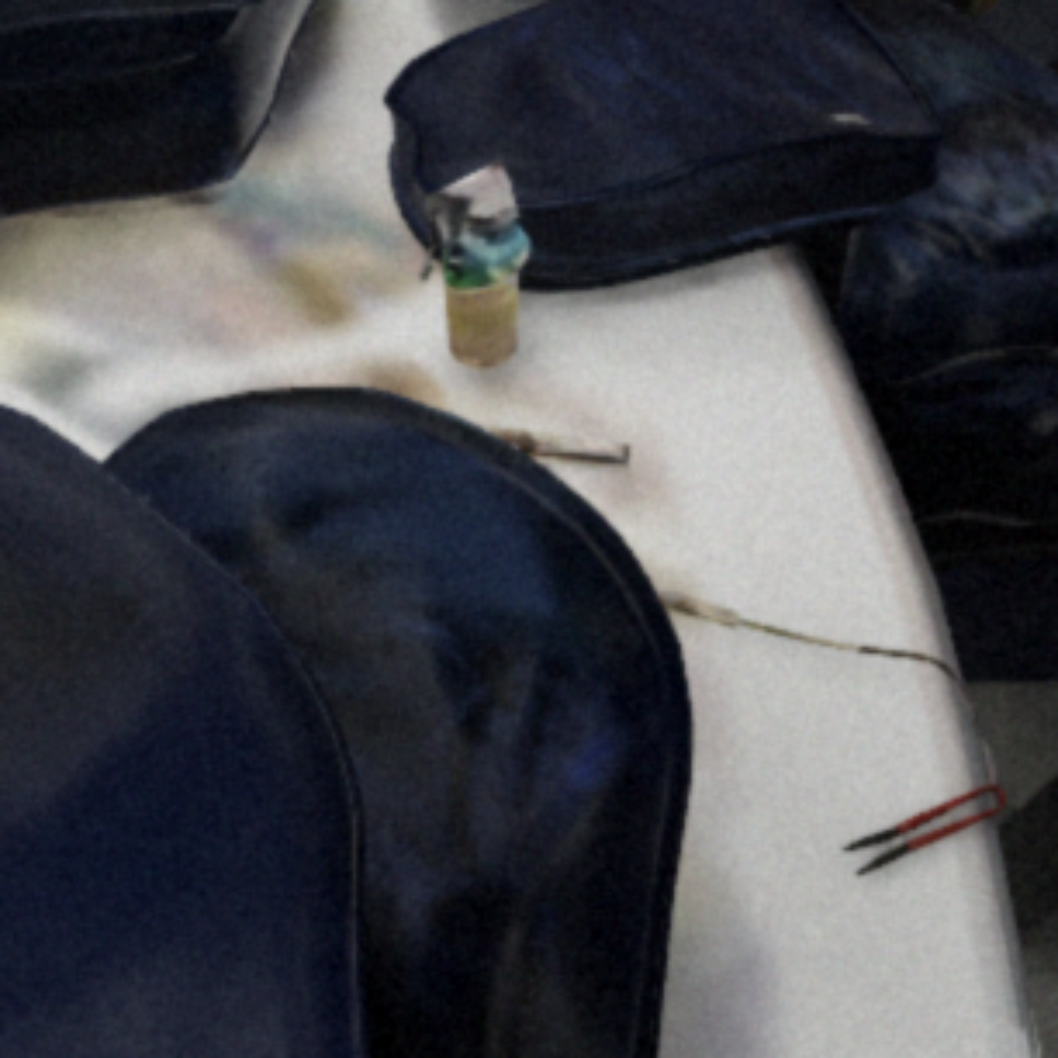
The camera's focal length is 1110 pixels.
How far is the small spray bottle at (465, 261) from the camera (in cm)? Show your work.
Actual size ≈ 6.0 cm
Edge pixels: (425, 258), (521, 267)
Size in the image = √((521 - 425)² + (267 - 258)²) = 96 px
Distance from the camera = focal length × actual size / size in the image = 1110 × 6.0 / 96 = 69.4 cm
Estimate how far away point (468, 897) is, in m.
0.33
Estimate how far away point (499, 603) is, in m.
0.40
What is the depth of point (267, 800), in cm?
25.5
